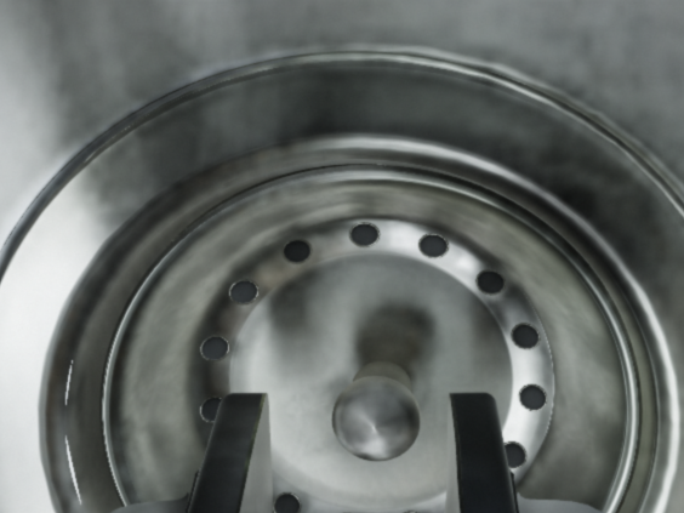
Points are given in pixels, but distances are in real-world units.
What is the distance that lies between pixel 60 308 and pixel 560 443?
8.2cm

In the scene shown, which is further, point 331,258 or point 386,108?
point 331,258

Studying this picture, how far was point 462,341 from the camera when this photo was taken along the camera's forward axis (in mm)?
181

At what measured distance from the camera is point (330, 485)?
190mm

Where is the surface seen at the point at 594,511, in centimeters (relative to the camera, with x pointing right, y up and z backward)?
(3.1, -3.1, -13.5)

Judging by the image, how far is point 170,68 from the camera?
0.15 meters

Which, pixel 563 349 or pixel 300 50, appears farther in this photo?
pixel 563 349

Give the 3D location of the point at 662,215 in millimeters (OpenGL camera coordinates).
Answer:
(44, 6, -151)

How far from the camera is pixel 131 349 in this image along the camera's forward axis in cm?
16.8

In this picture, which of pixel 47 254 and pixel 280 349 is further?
pixel 280 349

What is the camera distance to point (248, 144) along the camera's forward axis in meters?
0.15

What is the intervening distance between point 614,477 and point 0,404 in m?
0.09

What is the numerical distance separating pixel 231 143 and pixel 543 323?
60 mm

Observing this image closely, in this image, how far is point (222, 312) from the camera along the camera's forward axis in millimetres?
179

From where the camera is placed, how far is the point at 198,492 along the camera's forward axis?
0.446 feet

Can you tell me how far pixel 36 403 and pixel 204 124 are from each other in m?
0.05

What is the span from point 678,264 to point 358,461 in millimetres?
66

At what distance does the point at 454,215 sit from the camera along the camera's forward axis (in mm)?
165

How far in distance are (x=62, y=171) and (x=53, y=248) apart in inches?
0.45

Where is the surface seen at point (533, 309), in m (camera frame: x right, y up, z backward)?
(0.031, -0.009, -0.176)

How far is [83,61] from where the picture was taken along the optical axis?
0.481 ft
